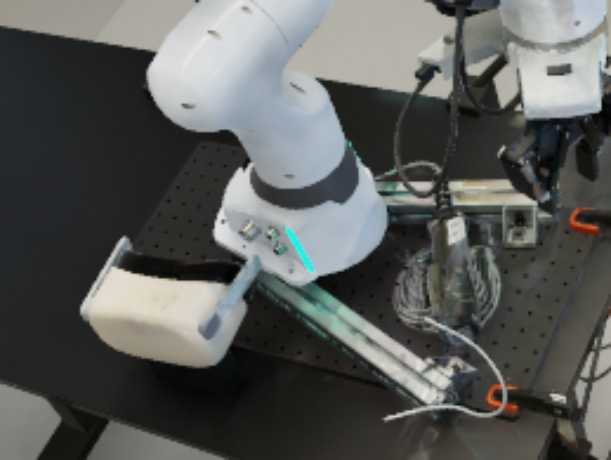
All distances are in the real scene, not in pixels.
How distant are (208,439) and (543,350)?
1.339ft

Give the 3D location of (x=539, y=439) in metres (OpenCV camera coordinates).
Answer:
(0.257, 0.232, 1.491)

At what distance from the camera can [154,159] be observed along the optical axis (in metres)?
1.963

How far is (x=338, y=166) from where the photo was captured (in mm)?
1558

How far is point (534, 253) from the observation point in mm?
1642

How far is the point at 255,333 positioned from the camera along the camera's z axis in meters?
1.688

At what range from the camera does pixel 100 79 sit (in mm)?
2113

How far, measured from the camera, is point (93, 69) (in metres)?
2.133

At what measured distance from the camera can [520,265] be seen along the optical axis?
5.371ft

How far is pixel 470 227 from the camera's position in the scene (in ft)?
5.569

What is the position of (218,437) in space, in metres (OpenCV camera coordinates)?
(-0.102, 0.245, 1.620)

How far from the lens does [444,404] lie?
4.996ft

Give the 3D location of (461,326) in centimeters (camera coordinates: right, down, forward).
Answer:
(17.9, 11.1, 155.8)

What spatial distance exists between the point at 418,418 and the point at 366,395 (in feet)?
0.245

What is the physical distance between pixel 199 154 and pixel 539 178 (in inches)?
30.39

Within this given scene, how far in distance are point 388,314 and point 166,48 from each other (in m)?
0.456
